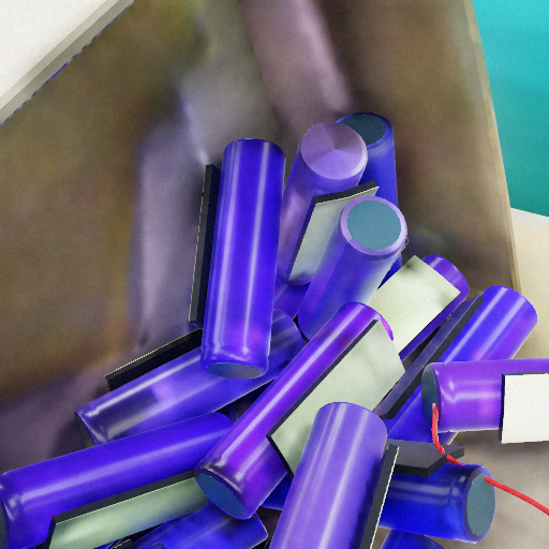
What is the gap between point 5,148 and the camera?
0.705 feet

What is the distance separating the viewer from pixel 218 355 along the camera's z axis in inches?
9.57

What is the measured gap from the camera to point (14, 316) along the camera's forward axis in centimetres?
23.2

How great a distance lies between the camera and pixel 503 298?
0.900 feet

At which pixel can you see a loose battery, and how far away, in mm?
(239, 249), 254 mm

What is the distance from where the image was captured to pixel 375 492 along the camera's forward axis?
0.686 ft

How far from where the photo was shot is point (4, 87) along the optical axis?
135mm

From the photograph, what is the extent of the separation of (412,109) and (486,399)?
0.273 ft

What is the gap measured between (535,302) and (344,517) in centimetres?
12.2

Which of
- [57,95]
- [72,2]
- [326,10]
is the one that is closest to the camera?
[72,2]

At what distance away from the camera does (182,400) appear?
0.835 ft

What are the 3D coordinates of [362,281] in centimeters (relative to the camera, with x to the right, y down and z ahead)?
(2.4, 0.2, 25.4)

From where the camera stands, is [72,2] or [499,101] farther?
[499,101]

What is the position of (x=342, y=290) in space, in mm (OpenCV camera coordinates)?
(19, 4, 261)

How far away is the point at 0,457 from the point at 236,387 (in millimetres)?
66

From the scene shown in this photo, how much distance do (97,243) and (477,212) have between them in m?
0.113

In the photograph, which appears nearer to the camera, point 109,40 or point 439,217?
point 109,40

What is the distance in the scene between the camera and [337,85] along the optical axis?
0.269 m
